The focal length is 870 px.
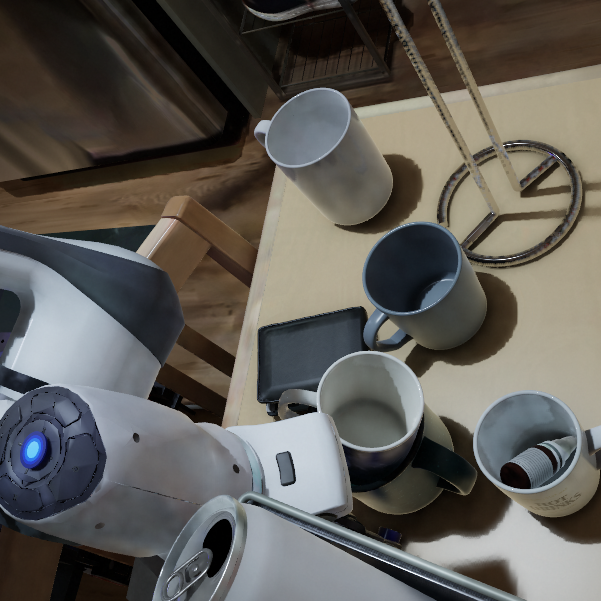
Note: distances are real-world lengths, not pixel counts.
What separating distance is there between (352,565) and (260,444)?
9.05 inches

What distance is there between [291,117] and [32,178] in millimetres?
1782

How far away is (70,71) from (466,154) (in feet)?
4.44

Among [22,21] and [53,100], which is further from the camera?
[53,100]

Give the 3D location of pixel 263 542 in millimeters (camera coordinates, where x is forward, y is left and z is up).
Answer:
(295, 13, -82)

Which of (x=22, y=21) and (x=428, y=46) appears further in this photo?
(x=428, y=46)

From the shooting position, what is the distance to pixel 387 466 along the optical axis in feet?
2.13

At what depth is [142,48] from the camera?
1.79m

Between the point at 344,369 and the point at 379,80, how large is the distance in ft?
4.97

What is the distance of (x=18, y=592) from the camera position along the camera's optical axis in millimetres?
772

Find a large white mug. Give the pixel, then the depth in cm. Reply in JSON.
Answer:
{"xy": [315, 140], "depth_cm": 87.7}

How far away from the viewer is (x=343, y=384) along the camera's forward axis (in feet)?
2.22

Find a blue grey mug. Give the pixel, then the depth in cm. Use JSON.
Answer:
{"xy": [428, 257], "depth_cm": 78.4}

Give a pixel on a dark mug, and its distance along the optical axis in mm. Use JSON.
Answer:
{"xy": [428, 478], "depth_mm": 691}

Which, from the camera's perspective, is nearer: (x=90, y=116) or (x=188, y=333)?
(x=188, y=333)

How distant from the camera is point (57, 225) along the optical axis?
93.28 inches

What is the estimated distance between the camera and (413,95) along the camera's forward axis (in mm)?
1982

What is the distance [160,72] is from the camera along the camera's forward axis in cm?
184.9

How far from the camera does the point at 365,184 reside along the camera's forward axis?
0.83 meters

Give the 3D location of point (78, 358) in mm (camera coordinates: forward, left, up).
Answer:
(517, 132, -35)
